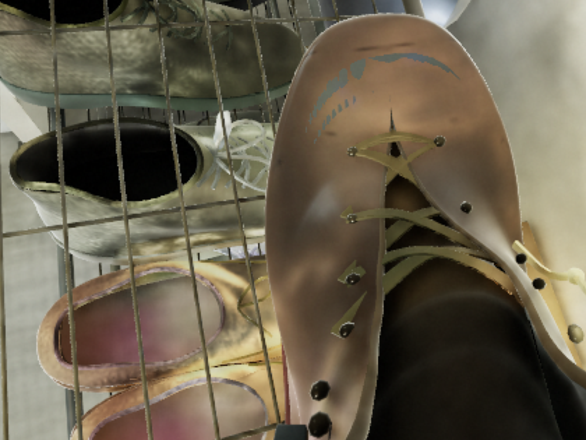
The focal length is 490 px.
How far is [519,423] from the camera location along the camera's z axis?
113 millimetres

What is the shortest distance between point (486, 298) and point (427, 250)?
23 millimetres

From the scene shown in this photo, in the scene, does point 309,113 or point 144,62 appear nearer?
point 309,113

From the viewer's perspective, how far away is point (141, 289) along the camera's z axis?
42.9 cm

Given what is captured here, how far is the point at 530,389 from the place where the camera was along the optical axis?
125 millimetres

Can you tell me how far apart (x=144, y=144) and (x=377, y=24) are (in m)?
0.266

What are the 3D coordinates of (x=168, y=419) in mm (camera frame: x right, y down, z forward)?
(-94, 151, 401)

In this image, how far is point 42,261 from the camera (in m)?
0.767

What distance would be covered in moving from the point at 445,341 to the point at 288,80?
407 mm

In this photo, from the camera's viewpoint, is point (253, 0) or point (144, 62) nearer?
point (144, 62)

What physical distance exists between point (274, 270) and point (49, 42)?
0.307 m

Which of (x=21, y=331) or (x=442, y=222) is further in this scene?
(x=21, y=331)

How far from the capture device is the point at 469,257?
153mm

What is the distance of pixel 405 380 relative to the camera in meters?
0.127

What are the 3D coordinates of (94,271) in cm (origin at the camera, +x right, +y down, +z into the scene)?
(-29.1, 7.4, 77.1)

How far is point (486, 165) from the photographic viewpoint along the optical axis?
0.208m

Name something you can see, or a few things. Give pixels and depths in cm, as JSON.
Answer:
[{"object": "brown boot", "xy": [438, 266], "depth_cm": 15.4}]

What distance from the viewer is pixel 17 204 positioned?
78.3cm
